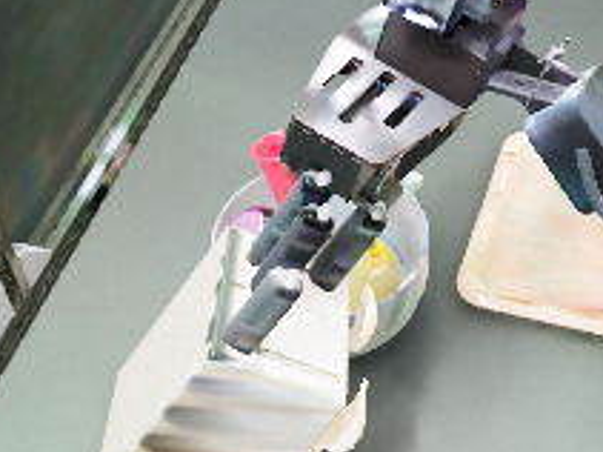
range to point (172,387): 45 cm
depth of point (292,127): 41 cm
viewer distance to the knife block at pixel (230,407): 44 cm
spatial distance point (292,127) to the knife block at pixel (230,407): 12 cm
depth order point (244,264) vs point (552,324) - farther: Point (552,324)
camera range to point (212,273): 46 cm
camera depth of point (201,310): 45 cm
